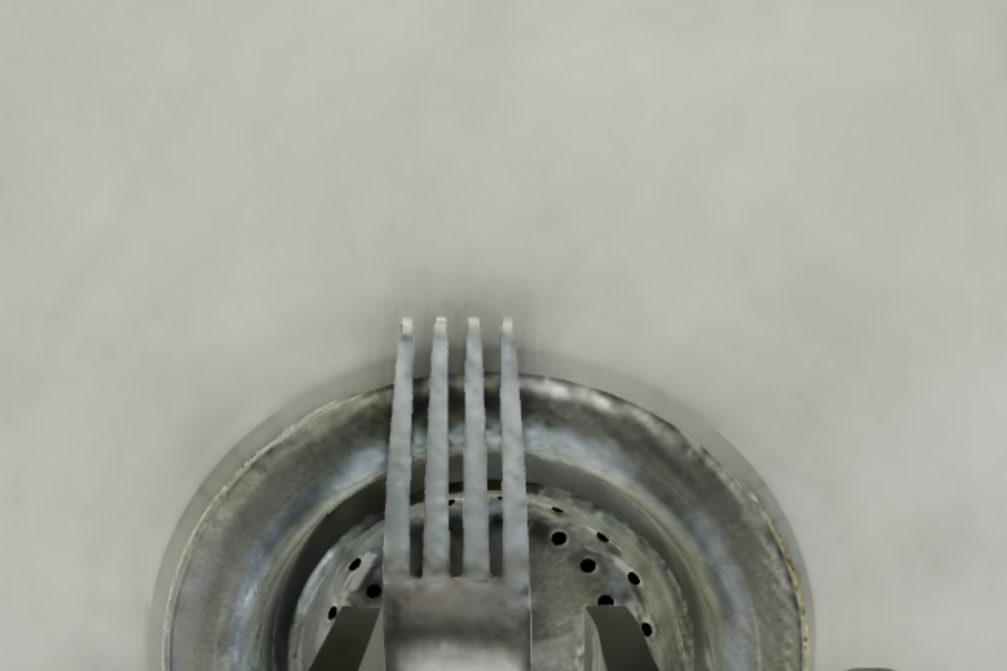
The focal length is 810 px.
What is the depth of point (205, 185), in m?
0.129
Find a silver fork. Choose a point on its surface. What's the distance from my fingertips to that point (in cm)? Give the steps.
Where the fingertips would meet: pixel (484, 665), depth: about 12.6 cm
Silver fork: pixel (475, 616), depth: about 13.5 cm
Ahead = object depth - fingertip depth = 13.5 - 12.6 = 0.9 cm
Right of the fingertips: about -0.2 cm
Down from the fingertips: about -0.5 cm
Straight-line distance = sqrt(ahead^2 + right^2 + down^2) = sqrt(0.9^2 + (-0.2)^2 + (-0.5)^2) = 1.0 cm
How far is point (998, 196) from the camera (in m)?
0.129
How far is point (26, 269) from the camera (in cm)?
12.8
